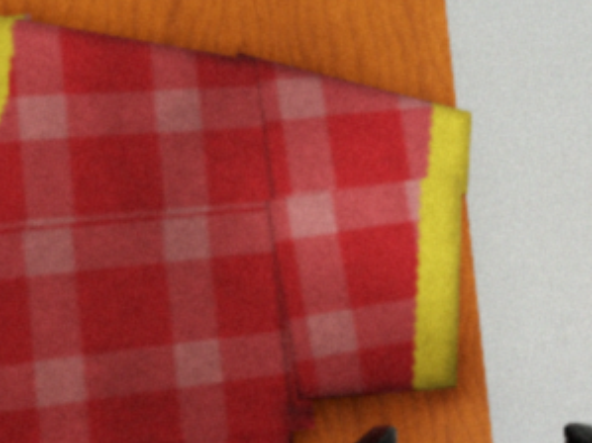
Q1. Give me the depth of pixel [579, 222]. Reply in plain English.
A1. I'd estimate 9.7in.

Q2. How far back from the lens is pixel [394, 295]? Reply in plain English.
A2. I'd estimate 6.6in.

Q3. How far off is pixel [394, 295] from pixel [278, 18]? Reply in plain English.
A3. About 4.1in apart.

